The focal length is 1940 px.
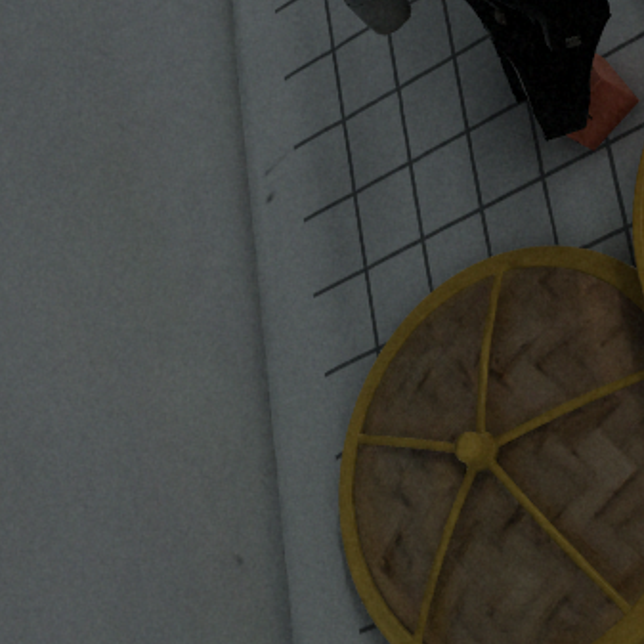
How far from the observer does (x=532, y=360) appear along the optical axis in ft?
2.98

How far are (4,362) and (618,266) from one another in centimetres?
29.3

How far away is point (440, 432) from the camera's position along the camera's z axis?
93.2cm

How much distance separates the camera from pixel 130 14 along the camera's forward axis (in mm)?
1094

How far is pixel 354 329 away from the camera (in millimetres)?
1032

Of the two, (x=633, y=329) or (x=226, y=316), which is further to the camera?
(x=226, y=316)

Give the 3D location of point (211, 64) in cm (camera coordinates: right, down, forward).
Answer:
(-6.5, -15.2, 113.6)

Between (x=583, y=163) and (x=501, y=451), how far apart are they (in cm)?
15.6

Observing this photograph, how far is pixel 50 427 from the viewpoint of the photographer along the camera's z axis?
930 mm

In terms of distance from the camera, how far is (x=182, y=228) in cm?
106.1

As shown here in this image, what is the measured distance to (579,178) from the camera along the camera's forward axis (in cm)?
95.5

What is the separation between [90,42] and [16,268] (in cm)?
16.7

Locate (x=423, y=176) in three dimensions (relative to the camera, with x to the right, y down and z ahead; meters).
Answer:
(0.054, -0.077, 1.027)

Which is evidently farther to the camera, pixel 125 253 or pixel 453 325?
pixel 125 253

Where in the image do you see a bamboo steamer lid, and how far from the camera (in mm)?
(513, 432), 893 mm

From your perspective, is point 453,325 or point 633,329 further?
point 453,325

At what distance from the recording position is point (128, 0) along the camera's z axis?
109.7 cm

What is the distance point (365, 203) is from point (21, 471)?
256 millimetres
